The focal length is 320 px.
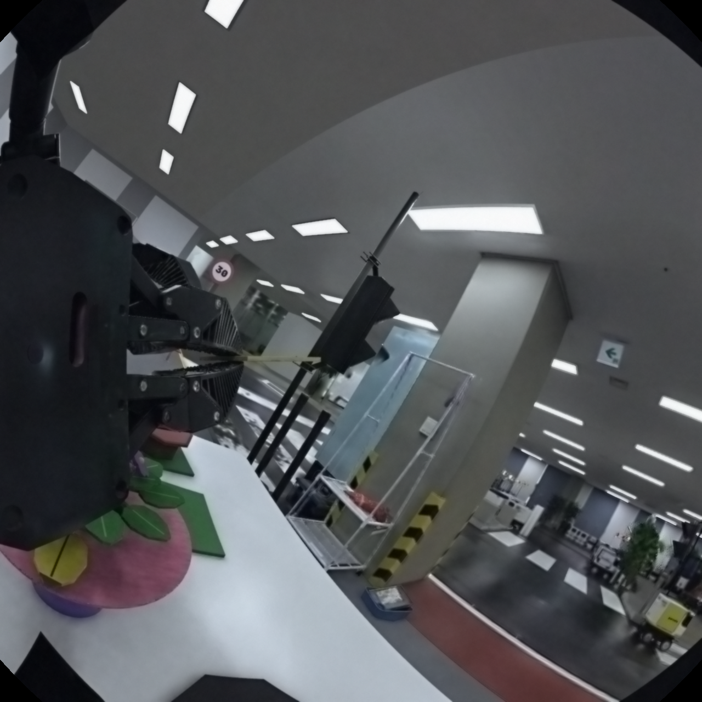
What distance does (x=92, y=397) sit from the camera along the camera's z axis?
0.06 m

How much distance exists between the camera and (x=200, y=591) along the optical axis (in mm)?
283

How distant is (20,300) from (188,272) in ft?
0.68

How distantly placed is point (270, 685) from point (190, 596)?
0.14 metres

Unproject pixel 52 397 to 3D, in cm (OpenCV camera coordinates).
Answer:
(-6.1, 0.9, 4.5)

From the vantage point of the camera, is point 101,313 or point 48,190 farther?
point 101,313

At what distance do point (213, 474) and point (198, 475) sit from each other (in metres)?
0.05

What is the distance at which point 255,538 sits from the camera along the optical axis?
18.56 inches

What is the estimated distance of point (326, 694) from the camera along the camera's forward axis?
8.16 inches

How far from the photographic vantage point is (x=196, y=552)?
1.136 feet

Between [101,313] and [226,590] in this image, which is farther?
[226,590]

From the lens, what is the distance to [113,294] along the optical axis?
0.07 metres

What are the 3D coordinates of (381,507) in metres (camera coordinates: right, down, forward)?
(0.194, 1.000, 1.887)

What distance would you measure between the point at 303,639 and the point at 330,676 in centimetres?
6.4

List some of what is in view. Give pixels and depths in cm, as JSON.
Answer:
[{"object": "rack", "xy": [339, 553], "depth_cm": 164.7}, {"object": "thin rectangular board", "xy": [214, 358], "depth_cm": 19.0}]

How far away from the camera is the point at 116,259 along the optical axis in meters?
0.06

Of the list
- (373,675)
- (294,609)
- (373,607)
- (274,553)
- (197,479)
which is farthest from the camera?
(373,607)

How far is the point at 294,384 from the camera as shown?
6.892ft
